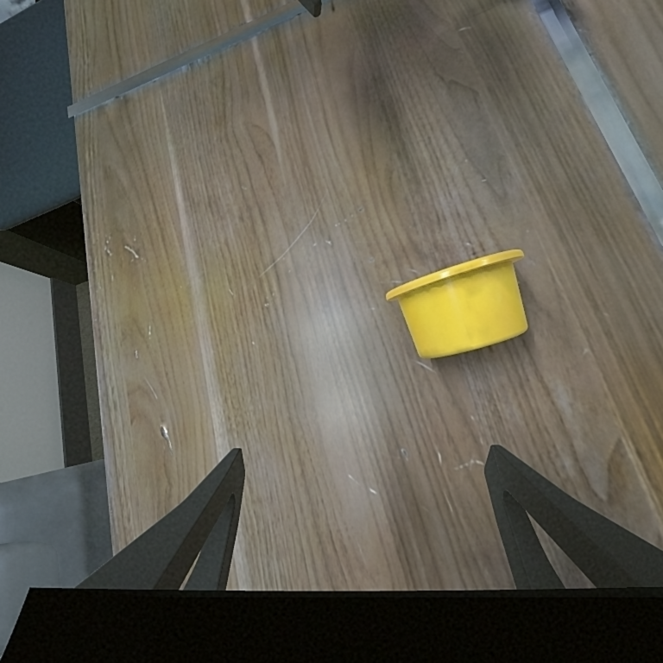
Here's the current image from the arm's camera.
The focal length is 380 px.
[INFO] point column 622, row 426 range from camera: 24.3 centimetres
[INFO] larger camera distance point column 412, row 199 or point column 158, row 548: Point column 412, row 199
[INFO] point column 154, row 327 depth: 34.2 centimetres
